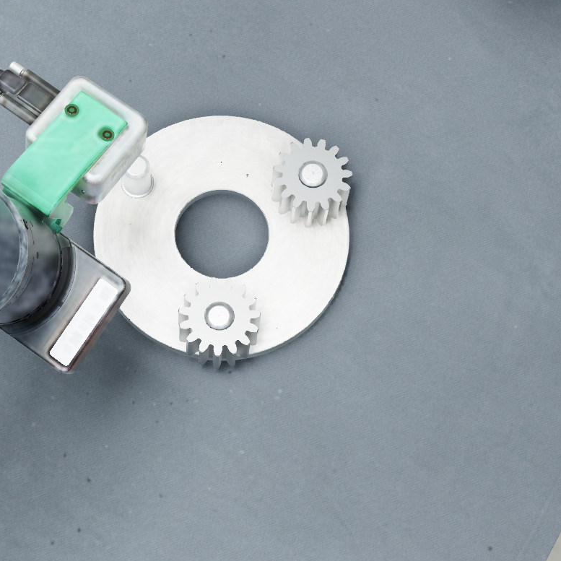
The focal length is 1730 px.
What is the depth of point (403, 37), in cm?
98.3
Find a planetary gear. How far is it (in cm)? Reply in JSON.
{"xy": [305, 197], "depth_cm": 91.2}
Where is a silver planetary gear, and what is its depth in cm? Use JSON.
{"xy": [240, 331], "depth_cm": 88.6}
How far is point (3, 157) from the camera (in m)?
0.948
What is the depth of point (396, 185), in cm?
95.2
